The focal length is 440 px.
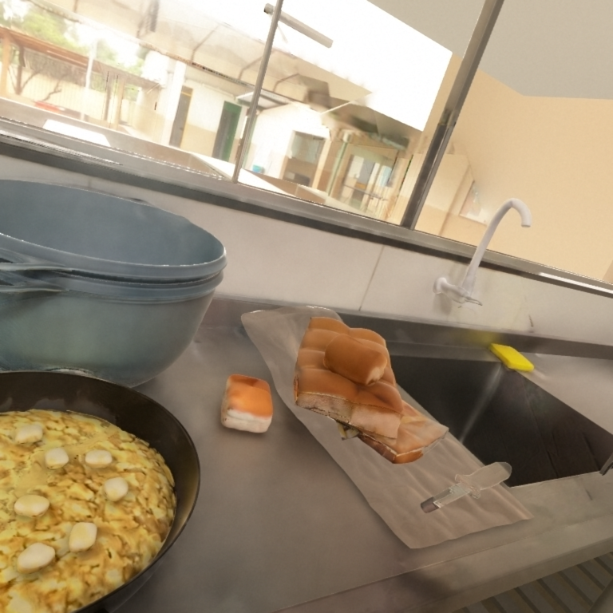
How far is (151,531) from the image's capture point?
1.183ft

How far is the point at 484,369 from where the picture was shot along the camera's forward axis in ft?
4.000

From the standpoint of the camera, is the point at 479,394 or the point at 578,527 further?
the point at 479,394

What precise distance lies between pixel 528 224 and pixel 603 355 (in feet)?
3.612

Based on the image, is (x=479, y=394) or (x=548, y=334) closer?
(x=479, y=394)

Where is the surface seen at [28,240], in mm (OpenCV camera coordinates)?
(-401, -95, 627)

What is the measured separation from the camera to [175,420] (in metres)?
0.451

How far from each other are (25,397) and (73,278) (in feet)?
0.476

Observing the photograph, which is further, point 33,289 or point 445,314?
point 445,314

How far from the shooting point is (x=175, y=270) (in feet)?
1.537

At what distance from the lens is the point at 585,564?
1553 millimetres

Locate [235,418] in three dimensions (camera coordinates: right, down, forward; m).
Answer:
(-0.094, 0.148, 0.575)

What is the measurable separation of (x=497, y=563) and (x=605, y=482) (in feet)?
1.370

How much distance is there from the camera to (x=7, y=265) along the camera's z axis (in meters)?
0.370

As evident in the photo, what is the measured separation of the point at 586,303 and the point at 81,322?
62.64 inches

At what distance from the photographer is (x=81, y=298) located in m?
0.427

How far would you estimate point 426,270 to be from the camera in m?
1.092
